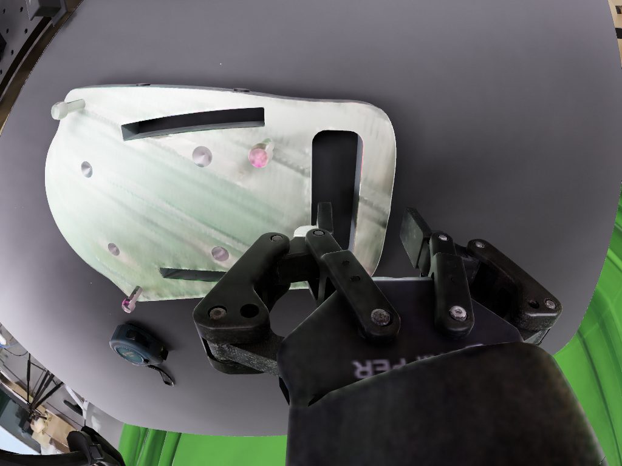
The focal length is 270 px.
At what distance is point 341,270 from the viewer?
0.09 m

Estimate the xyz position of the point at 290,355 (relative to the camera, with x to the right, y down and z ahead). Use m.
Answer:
(-0.006, 0.033, 0.068)

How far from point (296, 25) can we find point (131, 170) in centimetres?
13.5

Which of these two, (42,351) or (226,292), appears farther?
(42,351)

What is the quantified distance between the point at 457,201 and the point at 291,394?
17.6 centimetres

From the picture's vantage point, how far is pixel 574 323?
28.0cm

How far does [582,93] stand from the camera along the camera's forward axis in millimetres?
120

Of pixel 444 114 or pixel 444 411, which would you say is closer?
pixel 444 411

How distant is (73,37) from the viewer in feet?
0.36

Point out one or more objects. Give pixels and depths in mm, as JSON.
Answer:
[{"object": "pale flat plate", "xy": [181, 197], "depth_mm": 159}, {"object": "blue tape measure", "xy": [123, 341], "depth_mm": 238}]

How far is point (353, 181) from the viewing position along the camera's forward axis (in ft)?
0.57

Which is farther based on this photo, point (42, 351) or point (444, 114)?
point (42, 351)

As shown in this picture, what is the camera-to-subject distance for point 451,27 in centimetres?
11.6

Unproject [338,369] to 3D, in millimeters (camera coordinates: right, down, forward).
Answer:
(7, 35, 64)

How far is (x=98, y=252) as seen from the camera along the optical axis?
0.19 metres

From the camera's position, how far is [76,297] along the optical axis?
0.26 meters

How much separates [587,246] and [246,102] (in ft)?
1.22

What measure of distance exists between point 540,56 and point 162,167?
0.890 feet
